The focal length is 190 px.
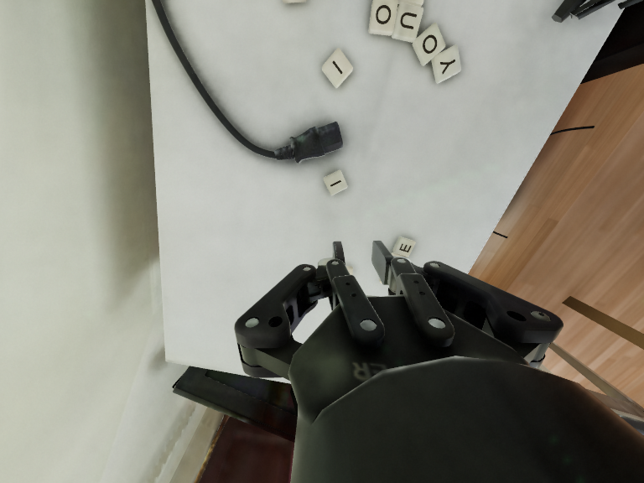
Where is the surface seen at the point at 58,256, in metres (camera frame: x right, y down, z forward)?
(-0.271, 0.015, 0.199)

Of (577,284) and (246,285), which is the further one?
(577,284)

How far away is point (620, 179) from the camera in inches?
29.94

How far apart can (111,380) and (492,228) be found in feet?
1.927

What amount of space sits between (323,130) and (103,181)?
0.258 metres

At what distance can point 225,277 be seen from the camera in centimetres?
23.4

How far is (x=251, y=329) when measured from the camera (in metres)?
0.077

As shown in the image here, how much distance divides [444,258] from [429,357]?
0.619ft

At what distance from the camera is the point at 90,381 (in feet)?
0.912

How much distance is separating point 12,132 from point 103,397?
38.4 cm

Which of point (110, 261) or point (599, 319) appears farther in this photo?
point (599, 319)

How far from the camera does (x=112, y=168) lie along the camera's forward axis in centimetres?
22.6

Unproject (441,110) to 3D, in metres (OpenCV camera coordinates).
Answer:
(0.106, -0.116, 0.171)

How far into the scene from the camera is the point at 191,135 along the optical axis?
18.0 cm

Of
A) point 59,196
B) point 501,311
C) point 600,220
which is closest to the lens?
point 501,311

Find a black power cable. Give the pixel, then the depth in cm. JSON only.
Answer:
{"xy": [327, 135], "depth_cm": 16.2}

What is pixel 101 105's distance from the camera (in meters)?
0.198

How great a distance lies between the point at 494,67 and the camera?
0.160 meters
